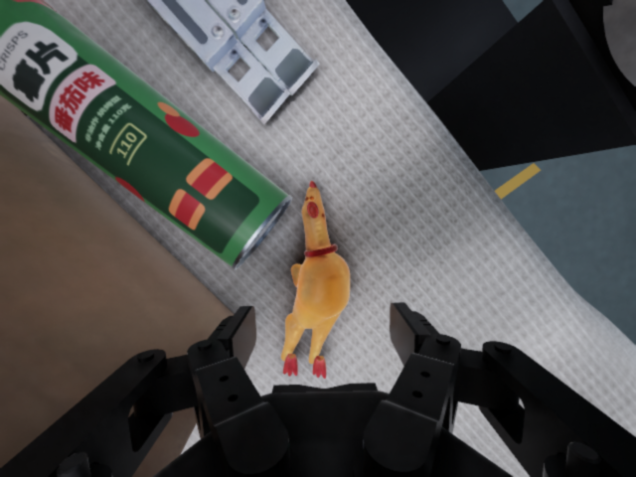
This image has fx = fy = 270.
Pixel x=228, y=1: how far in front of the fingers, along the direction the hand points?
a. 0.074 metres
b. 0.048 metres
a
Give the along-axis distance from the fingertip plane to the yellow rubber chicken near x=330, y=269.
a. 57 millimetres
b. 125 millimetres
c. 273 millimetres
a
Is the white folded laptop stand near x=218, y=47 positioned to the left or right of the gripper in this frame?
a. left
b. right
a
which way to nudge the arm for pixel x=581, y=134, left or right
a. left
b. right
b
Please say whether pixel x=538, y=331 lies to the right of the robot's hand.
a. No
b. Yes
b
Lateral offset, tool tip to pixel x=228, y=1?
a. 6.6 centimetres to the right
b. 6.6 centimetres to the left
b
